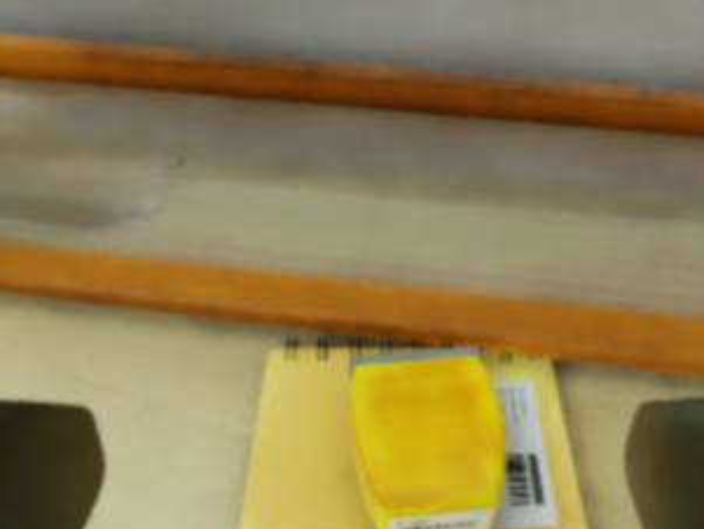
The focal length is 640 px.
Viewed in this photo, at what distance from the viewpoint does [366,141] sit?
32.7 centimetres

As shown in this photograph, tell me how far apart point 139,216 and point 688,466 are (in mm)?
260

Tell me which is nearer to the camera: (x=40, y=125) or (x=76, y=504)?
(x=76, y=504)

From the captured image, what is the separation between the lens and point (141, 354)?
0.246 m

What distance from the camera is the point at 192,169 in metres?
0.312

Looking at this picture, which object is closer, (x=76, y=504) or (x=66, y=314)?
(x=76, y=504)

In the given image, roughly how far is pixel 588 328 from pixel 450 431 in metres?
0.074

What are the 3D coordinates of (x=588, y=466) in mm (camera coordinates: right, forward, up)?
(79, 203, -67)

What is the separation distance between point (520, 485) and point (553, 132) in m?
0.202

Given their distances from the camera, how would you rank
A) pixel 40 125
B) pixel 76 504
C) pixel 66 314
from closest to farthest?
1. pixel 76 504
2. pixel 66 314
3. pixel 40 125

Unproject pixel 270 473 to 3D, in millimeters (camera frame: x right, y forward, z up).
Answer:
(-25, 198, -66)

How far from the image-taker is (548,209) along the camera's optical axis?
28.1cm

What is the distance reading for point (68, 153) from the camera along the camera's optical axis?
32.5 centimetres

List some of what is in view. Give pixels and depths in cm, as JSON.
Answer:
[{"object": "small yellow box", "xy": [401, 450], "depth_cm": 17.6}]

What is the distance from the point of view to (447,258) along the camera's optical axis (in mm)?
259

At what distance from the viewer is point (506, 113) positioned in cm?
34.1

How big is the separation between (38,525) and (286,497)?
0.429ft

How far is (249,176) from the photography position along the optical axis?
0.306m
